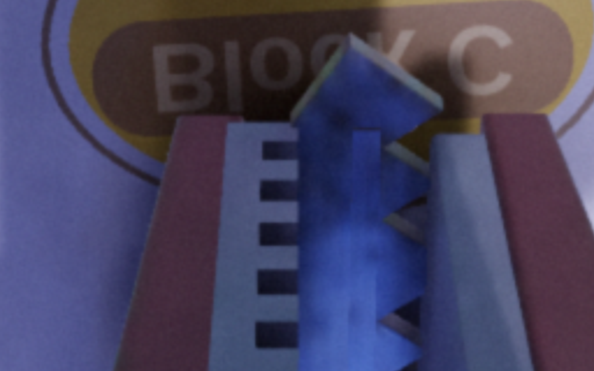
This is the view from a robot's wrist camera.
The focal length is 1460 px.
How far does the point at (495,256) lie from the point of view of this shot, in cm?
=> Approximately 7.3cm.
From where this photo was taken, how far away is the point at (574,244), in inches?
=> Approximately 2.9in.
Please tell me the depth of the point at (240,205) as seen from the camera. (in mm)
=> Maybe 76mm.
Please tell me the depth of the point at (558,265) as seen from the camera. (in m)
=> The camera is 0.072m from the point at (558,265).
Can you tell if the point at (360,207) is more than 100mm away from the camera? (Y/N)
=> N
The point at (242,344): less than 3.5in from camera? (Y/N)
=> Y
